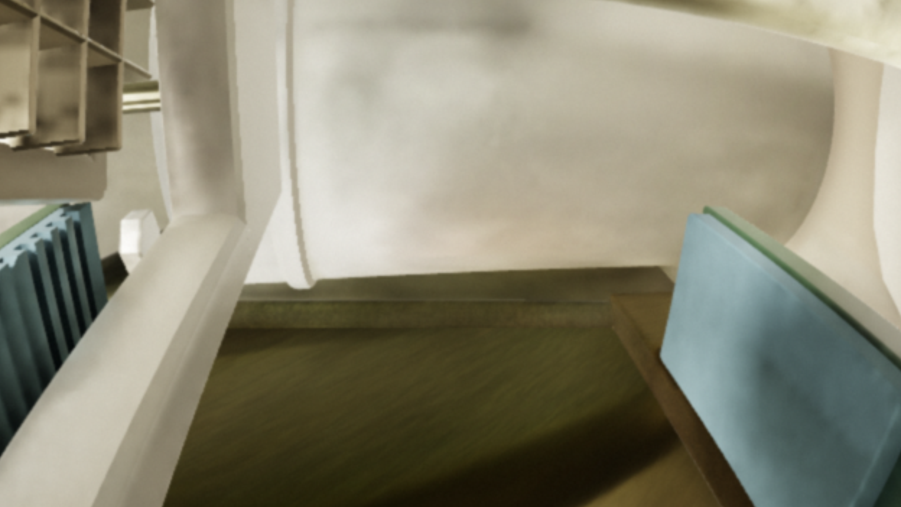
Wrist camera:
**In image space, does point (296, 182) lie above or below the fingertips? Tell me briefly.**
In the image, point (296, 182) is above the fingertips.

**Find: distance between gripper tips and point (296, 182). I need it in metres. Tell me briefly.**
Looks like 0.120 meters.

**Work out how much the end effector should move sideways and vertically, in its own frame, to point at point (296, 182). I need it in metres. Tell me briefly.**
It's 0.029 meters to the left and 0.016 meters down.

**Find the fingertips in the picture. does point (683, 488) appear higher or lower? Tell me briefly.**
In the picture, point (683, 488) appears lower than the fingertips.

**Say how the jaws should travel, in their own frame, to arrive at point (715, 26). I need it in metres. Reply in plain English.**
Should be 0.113 meters to the right, 0.043 meters up and 0.134 meters forward.

